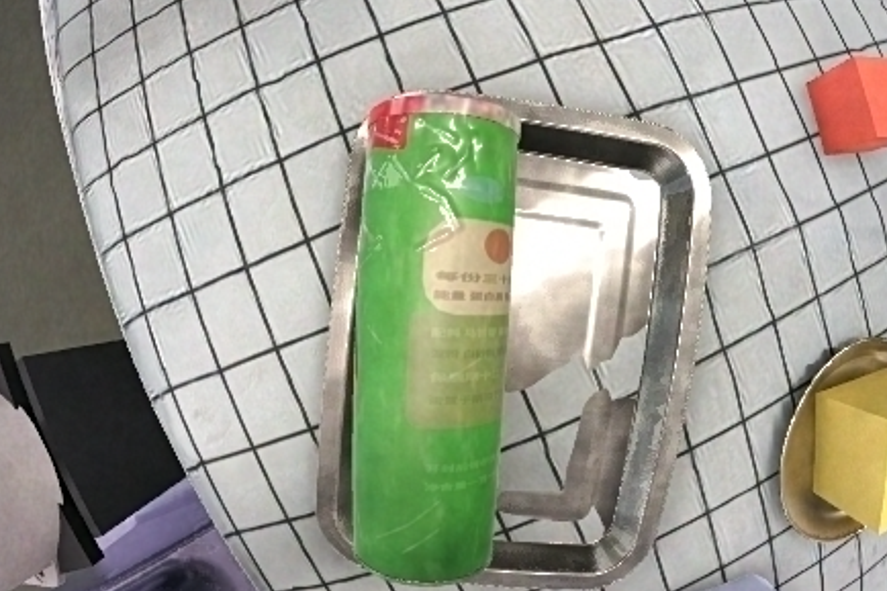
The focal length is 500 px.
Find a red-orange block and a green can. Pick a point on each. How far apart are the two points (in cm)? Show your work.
Red-orange block: pixel (873, 91), depth ≈ 20.4 cm
Green can: pixel (432, 442), depth ≈ 18.6 cm
Offset in the image plane ≈ 29.5 cm
Depth offset = 20.4 - 18.6 = 1.8 cm
Distance = √(offset in the image plane² + depth offset²) = √(29.5² + 1.8²) = 29.6 cm
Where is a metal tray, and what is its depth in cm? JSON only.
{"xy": [569, 209], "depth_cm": 25.3}
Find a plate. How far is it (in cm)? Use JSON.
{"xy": [796, 483], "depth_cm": 25.3}
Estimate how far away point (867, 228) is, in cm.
25.4
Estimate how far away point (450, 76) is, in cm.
25.4
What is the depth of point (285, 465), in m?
0.25
